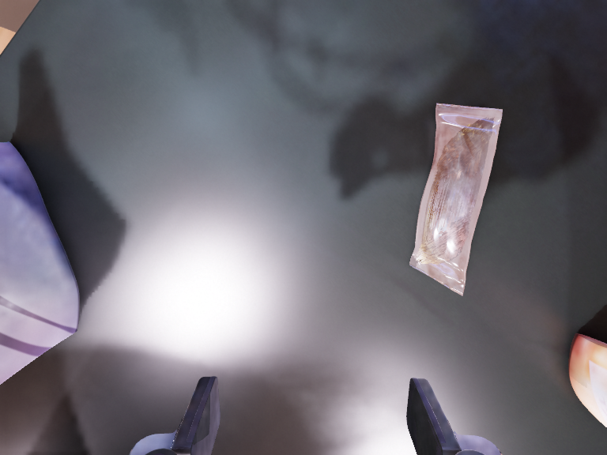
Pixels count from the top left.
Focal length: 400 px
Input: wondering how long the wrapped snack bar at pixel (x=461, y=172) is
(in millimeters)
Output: Best guess, 125 millimeters.
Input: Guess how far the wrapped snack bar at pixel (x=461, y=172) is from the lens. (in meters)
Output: Depth: 0.269 meters.
